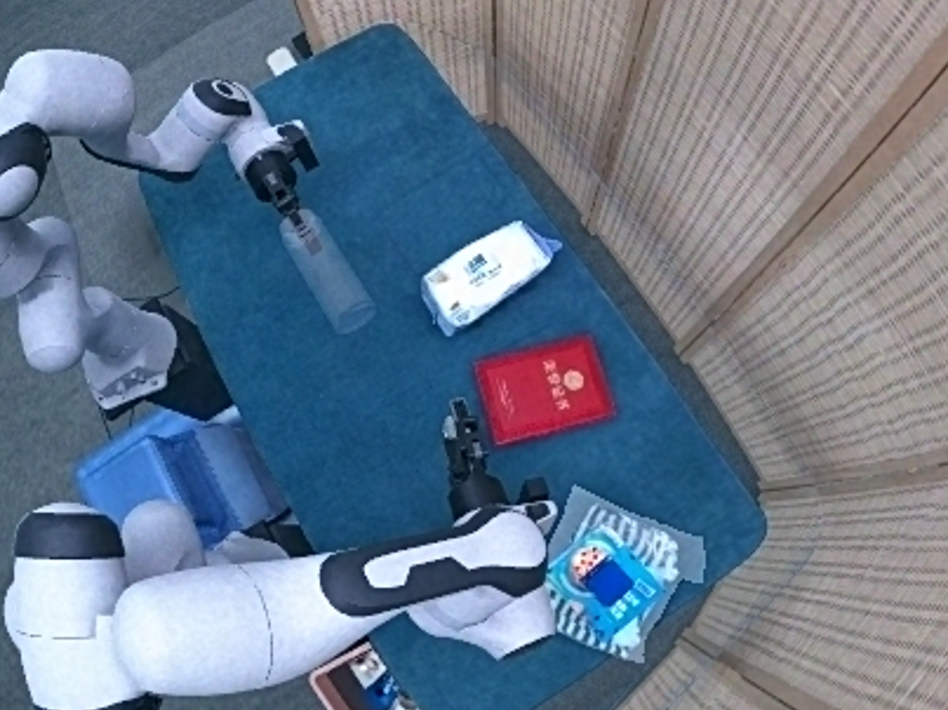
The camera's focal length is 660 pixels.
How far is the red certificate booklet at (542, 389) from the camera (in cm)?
117.1
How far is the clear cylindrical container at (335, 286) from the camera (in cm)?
96.5
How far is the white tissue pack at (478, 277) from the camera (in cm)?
117.1
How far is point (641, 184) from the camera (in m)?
1.575
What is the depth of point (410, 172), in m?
1.306
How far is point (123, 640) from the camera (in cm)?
39.5
